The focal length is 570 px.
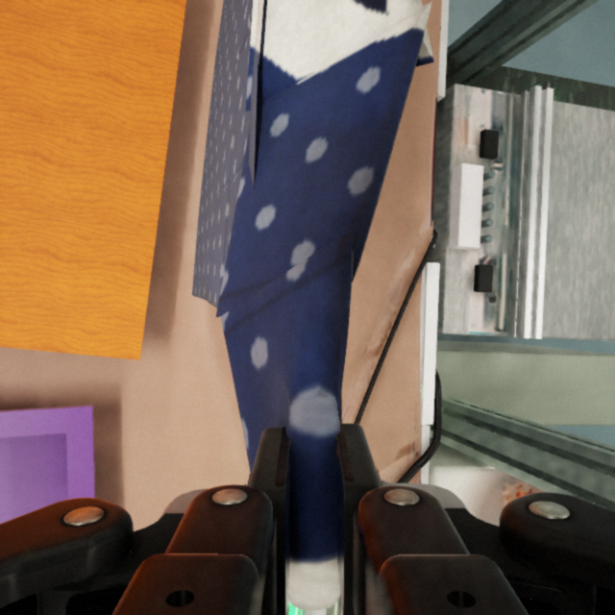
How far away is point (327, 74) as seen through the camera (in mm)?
184

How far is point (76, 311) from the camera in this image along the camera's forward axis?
491 mm

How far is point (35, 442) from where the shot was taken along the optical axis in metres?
0.544

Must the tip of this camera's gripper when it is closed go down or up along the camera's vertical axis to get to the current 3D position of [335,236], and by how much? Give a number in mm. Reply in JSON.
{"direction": "up", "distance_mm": 55}

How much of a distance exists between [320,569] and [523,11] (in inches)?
37.81

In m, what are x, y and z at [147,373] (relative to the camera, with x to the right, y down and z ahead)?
(-0.161, 0.066, 0.576)

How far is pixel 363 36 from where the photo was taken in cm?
18.0

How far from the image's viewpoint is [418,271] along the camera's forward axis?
638mm

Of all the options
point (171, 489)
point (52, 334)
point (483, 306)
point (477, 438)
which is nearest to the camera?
point (52, 334)

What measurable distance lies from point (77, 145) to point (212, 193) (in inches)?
5.91

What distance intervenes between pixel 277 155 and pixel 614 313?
781 millimetres

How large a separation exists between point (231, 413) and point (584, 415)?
33.04 inches

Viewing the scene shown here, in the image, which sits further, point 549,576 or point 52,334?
point 52,334

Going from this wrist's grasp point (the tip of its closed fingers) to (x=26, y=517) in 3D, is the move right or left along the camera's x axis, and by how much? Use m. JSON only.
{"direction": "left", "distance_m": 0.037}

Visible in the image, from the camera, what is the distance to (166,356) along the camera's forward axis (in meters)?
0.581

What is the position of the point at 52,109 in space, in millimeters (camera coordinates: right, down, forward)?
(-216, -168, 485)

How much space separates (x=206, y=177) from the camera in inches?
19.75

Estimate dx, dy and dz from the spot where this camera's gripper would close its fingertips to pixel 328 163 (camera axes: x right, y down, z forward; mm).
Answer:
(5, -78, 42)

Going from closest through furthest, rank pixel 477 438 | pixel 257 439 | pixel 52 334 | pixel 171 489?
pixel 257 439, pixel 52 334, pixel 171 489, pixel 477 438

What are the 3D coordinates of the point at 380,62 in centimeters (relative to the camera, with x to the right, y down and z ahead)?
(2.1, -7.2, 16.9)

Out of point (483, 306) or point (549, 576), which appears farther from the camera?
point (483, 306)

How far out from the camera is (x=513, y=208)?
0.775m

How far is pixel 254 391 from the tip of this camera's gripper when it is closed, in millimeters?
35

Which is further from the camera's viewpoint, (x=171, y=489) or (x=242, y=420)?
(x=171, y=489)

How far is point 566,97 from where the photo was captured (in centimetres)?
112.3

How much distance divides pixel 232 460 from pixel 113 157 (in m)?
0.322

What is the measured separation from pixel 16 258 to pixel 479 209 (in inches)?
21.04
